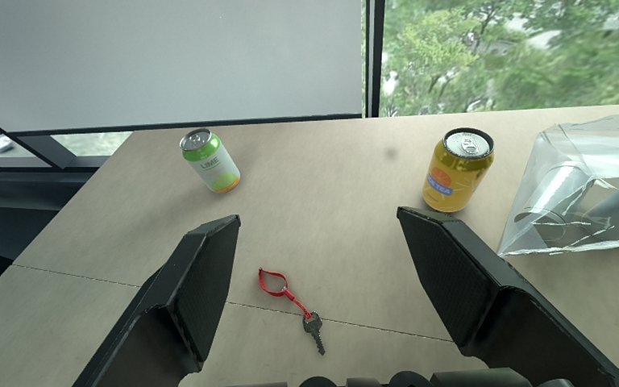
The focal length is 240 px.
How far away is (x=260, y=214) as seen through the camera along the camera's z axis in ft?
1.382

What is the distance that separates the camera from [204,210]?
0.451m

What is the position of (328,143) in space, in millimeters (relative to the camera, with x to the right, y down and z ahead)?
(40, -106, 502)

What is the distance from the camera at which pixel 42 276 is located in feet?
1.401

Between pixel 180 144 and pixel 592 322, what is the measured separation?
1.890 ft

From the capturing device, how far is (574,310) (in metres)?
0.265

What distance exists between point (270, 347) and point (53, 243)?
1.631 feet

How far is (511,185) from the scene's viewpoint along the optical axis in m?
0.368

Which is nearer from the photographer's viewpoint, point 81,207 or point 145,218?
point 145,218

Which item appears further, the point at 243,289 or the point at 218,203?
the point at 218,203

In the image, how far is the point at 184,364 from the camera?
0.209ft

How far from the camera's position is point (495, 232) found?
13.01 inches

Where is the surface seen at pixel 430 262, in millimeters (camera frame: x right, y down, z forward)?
(40, 23, 80)

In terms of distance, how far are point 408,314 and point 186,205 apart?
0.421m

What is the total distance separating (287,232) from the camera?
390mm

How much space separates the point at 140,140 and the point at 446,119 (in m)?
0.746

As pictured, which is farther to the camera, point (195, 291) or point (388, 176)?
point (388, 176)
